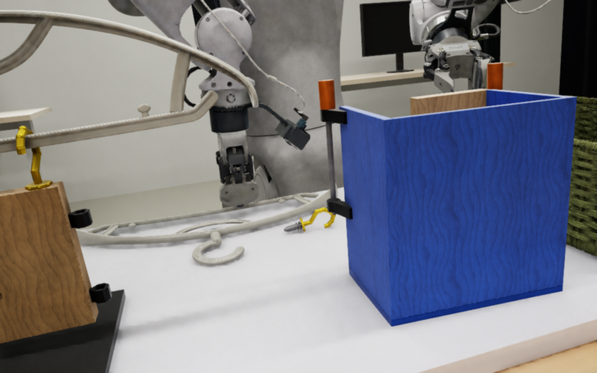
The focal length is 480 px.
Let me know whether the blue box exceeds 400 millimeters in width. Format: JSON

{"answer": false}

